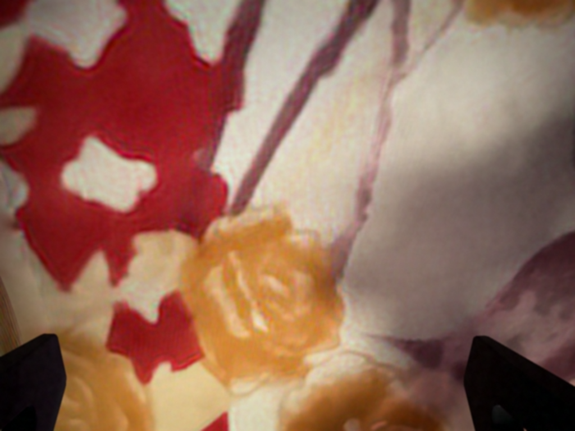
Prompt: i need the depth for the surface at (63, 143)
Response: 26.8 cm

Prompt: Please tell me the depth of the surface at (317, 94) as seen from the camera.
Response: 26.0 cm

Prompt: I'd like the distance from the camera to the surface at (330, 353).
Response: 36.0 cm

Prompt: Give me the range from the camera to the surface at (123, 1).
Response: 23.4 cm

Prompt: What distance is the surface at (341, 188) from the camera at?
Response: 29.4 cm

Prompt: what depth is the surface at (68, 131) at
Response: 26.5 cm

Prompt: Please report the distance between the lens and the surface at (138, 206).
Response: 29.2 cm

